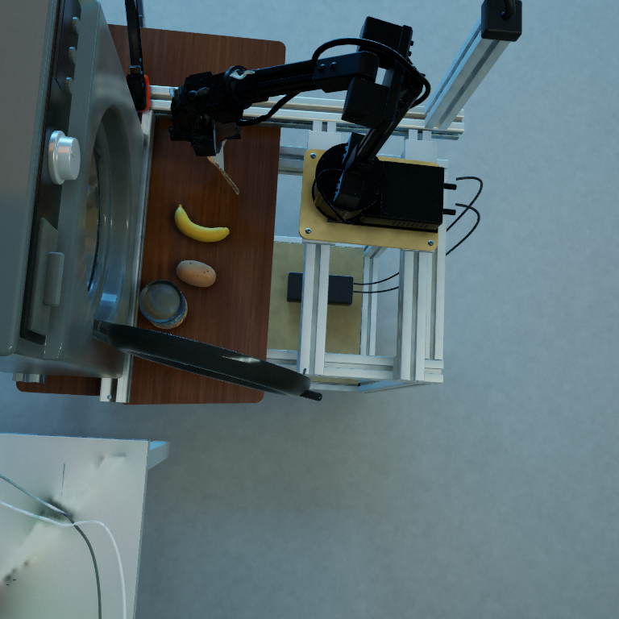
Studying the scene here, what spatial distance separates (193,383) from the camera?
42.03 inches

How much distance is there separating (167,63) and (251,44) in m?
0.142

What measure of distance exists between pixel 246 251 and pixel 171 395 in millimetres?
252

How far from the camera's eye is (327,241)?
106.5 cm

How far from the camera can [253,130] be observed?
1.136 meters

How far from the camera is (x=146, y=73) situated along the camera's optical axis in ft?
3.714

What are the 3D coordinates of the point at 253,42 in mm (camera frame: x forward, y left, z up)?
(1158, 93, 444)

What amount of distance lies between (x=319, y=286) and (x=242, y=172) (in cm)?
23.0

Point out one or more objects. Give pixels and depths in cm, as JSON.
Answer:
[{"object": "yellow banana", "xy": [185, 226], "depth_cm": 107.3}, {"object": "washing machine door", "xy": [217, 368], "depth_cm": 74.0}, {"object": "blue soup can", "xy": [168, 304], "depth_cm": 100.5}, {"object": "light brown potato", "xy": [195, 269], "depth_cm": 105.3}, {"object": "washing machine dial", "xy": [59, 150], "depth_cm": 64.2}, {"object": "grey washing machine soap drawer", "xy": [43, 269], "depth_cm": 63.4}]

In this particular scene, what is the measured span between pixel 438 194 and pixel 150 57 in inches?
20.52

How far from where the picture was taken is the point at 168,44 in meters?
1.143

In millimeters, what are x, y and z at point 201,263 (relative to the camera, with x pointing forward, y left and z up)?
(1066, 166, 71)

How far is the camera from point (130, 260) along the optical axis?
1.025m

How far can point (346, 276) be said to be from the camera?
67.02 inches

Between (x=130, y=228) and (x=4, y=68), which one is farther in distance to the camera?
(x=130, y=228)

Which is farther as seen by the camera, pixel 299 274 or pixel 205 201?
pixel 299 274

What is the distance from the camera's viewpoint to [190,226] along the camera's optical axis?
3.522ft

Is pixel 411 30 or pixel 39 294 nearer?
pixel 39 294
